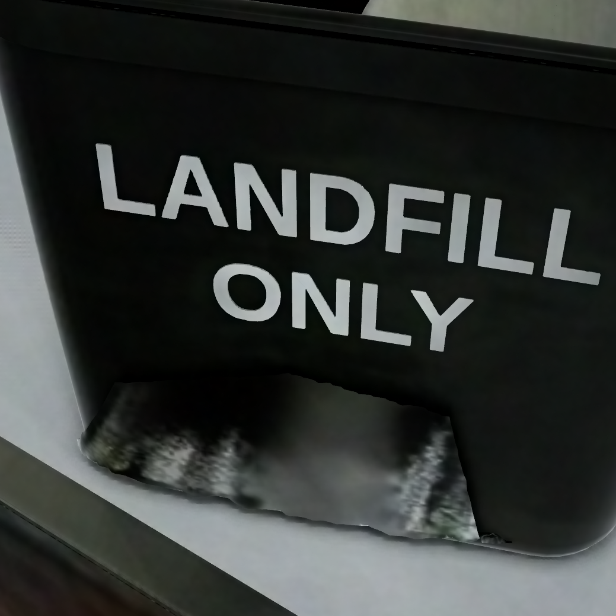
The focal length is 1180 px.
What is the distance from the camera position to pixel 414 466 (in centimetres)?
30.8

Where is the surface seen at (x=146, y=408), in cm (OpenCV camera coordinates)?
(-4.3, 2.7, 31.5)

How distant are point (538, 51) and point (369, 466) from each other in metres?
0.132

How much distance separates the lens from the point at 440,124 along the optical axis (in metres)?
0.238

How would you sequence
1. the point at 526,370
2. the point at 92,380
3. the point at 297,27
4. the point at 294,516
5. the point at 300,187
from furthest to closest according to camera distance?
1. the point at 294,516
2. the point at 92,380
3. the point at 526,370
4. the point at 300,187
5. the point at 297,27

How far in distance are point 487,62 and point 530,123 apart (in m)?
0.018

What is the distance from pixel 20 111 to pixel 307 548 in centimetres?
14.7

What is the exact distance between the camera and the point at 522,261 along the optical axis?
0.842 ft

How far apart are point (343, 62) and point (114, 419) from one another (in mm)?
135

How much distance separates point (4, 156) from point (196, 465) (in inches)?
8.02

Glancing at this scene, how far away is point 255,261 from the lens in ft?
0.899

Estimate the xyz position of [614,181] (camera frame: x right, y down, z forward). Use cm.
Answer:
(6.2, -2.5, 23.8)

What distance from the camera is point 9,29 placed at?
0.242 meters

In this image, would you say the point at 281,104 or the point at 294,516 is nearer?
the point at 281,104

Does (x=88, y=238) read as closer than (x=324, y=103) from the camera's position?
No

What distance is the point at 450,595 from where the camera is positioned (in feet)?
1.062

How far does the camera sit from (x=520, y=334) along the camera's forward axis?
27.1cm

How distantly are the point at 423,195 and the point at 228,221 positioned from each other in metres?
0.046

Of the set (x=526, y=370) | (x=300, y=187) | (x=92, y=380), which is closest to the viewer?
(x=300, y=187)

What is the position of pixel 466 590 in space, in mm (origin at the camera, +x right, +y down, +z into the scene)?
(44, 78, 325)

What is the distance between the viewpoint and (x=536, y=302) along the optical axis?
264mm

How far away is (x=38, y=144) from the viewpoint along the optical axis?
10.54 inches

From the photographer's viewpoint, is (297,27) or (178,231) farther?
(178,231)
